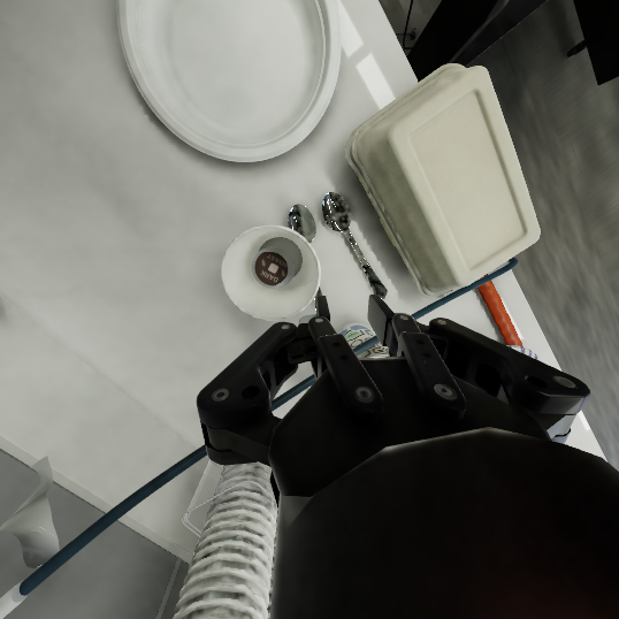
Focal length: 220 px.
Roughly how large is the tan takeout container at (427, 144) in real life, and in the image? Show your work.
Actual size ≈ 22.0 cm
Edge pixels: (404, 92), (498, 265)
Apparent size = √((498 - 404)² + (265 - 92)²) = 197 px
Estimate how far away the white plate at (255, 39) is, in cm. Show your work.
Actual size ≈ 22.6 cm
Edge pixels: (119, 39), (341, 39)
Apparent size = 341 - 119 = 222 px
Distance = focal length · actual size / apparent size = 220 · 22.6 / 222 = 22.4 cm
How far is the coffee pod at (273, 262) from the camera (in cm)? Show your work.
Actual size ≈ 5.1 cm
Edge pixels: (273, 246), (273, 288)
Apparent size = 288 - 246 = 42 px
Distance = focal length · actual size / apparent size = 220 · 5.1 / 42 = 26.7 cm
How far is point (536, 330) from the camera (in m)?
0.372
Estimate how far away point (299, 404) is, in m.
0.074
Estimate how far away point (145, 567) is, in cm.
26.1
